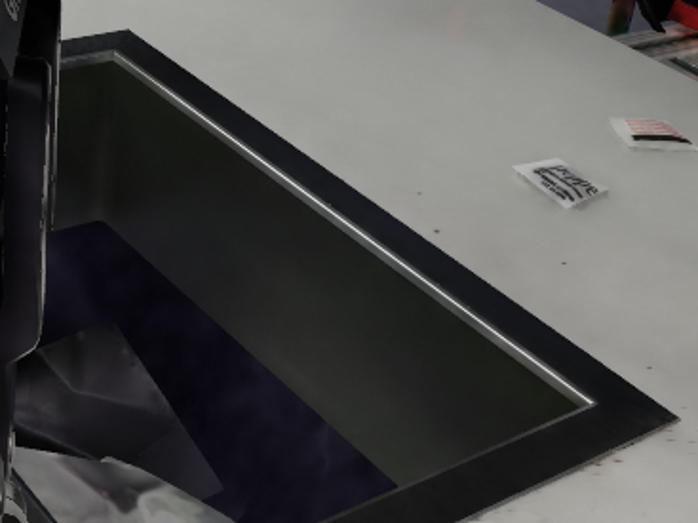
How far does the camera sit from the small white packet at (554, 174)? (in m) Round it.

0.49

Distance of the spot at pixel (613, 413) from the lens? (in m) Round it.

0.38

what's the real distance the spot at pixel (312, 238) to the spot at pixel (489, 390)
(in m) Round it.

0.09

How distant is the small white packet at (554, 174) from the spot at pixel (613, 413)? (in m) Round it.

0.14

Give me the depth of the spot at pixel (109, 58). (in m) Round it.

0.53

Which is closer to the camera if you compare the spot at pixel (312, 238) and the spot at pixel (274, 518)?

spot at pixel (312, 238)

How far is the spot at pixel (489, 390) from where the picture was taken? (in m) Round it.

0.41

